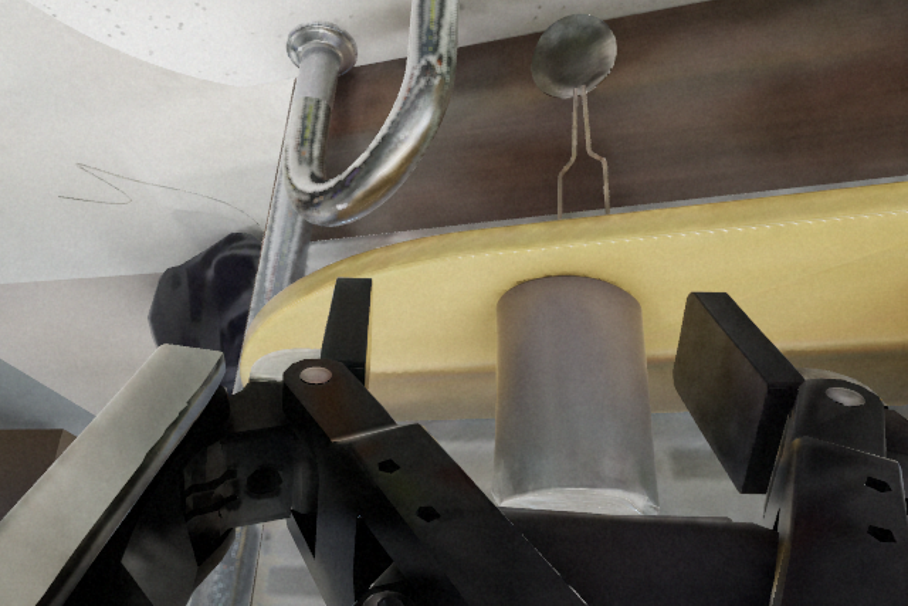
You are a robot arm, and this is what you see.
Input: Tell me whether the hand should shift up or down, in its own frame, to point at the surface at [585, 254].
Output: down
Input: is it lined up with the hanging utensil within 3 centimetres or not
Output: no
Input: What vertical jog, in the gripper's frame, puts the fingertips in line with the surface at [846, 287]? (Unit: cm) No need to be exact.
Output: 2 centimetres down
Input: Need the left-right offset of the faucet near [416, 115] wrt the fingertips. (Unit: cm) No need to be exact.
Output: 2 centimetres to the left
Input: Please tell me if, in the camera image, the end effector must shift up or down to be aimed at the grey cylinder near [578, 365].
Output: down
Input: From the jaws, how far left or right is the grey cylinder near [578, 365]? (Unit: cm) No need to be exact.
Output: 2 centimetres to the right
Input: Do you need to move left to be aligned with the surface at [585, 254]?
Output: no
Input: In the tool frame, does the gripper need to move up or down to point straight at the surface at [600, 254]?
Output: down
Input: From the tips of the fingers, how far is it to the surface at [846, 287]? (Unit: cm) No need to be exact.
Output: 12 centimetres
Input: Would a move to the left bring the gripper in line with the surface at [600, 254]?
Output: no
